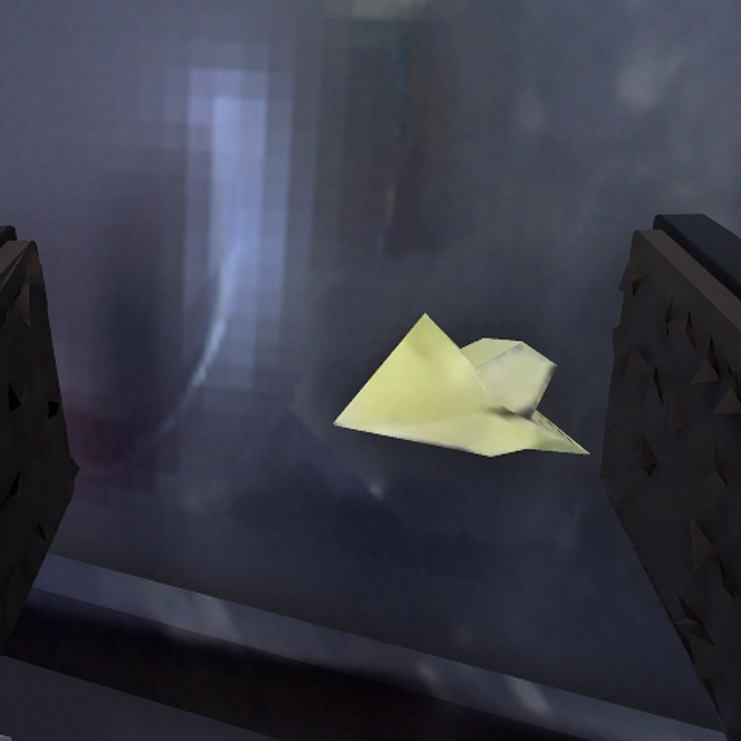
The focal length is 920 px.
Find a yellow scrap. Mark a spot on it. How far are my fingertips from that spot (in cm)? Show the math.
Where the fingertips would meet: pixel (335, 366), depth ≈ 8.1 cm
Yellow scrap: pixel (433, 385), depth ≈ 10.5 cm
Forward = object depth − fingertip depth = 10.5 − 8.1 = 2.4 cm
Right of the fingertips ≈ 1.1 cm
Down from the fingertips ≈ 0.2 cm
Straight-line distance = √(forward² + right² + down²) = √(2.4² + 1.1² + 0.2²) = 2.6 cm
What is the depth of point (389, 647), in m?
0.118
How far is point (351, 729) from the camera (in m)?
0.113
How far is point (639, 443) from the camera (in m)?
0.074
